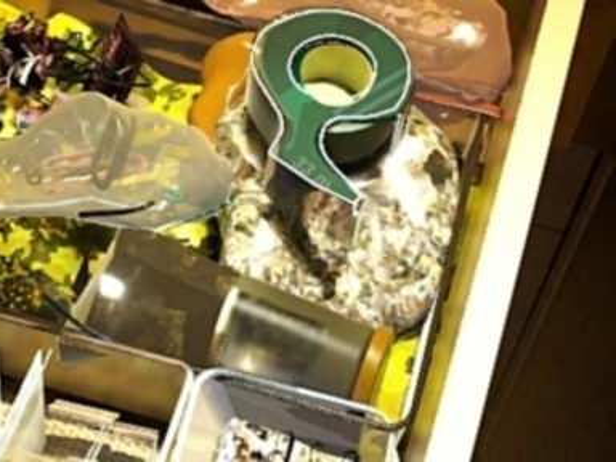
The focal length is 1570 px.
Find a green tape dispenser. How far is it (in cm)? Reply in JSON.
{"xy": [297, 71], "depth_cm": 58.0}
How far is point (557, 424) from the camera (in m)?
1.04
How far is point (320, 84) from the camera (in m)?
0.60
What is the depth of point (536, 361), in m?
0.99
